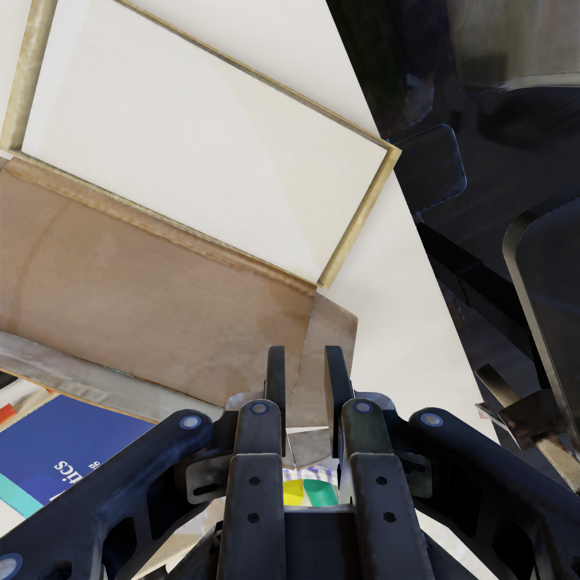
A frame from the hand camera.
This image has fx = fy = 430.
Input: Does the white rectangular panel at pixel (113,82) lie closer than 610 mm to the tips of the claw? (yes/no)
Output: Yes.
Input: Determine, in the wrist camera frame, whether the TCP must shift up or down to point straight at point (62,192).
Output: Up in the wrist-cam view.
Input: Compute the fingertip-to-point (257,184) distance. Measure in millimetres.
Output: 190 mm, roughly.
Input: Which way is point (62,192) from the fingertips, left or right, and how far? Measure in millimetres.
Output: Roughly 167 mm left for point (62,192).
